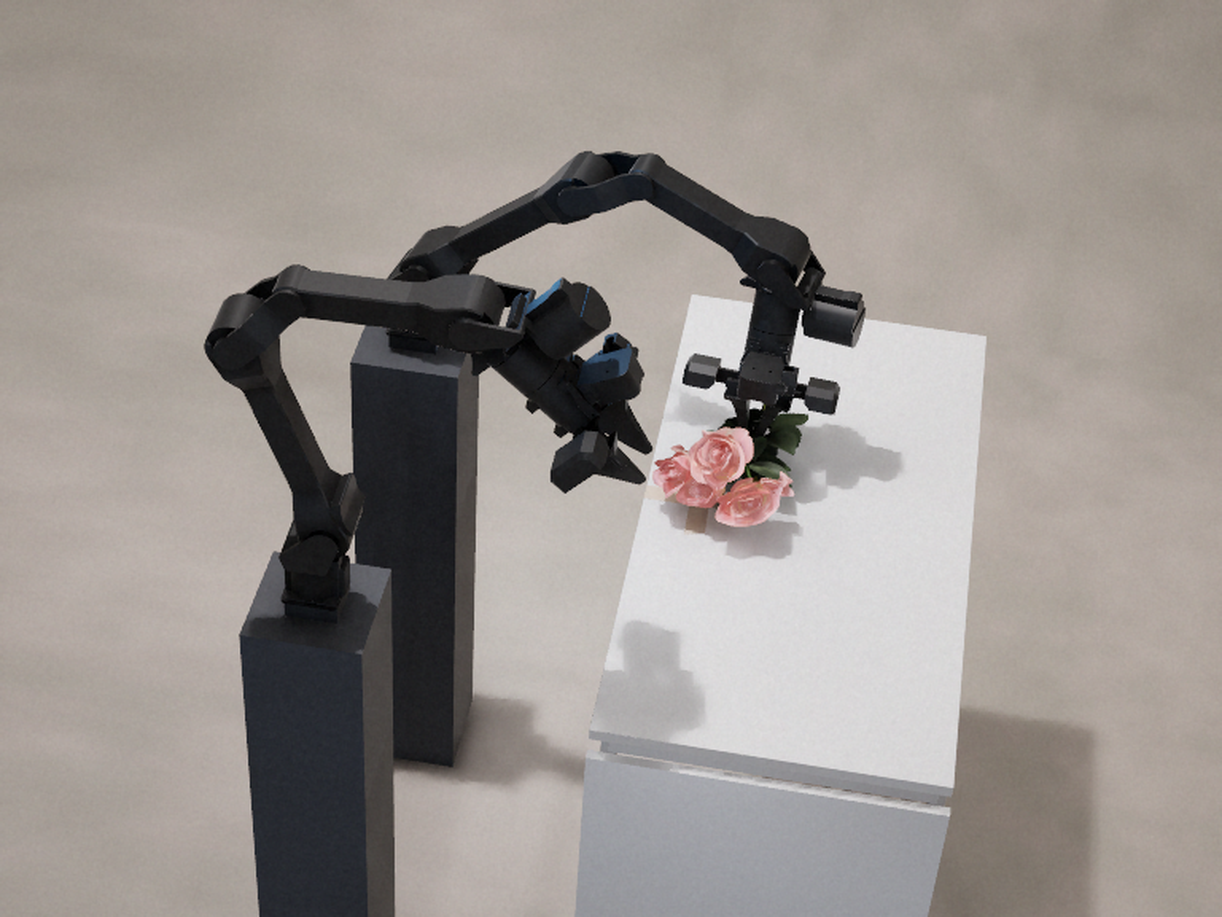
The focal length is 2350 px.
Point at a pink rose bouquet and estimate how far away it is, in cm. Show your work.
Location: (696, 464)
Edge pixels: (671, 450), (785, 471)
Apparent span = √((785 − 671)² + (471 − 450)²) = 116 px
True span ≈ 14.1 cm
Distance from the camera = focal length × true span / apparent span = 2350 × 14.1 / 116 = 285.6 cm
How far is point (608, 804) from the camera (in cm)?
258.6
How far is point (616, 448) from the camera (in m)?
2.404
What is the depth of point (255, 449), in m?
3.977
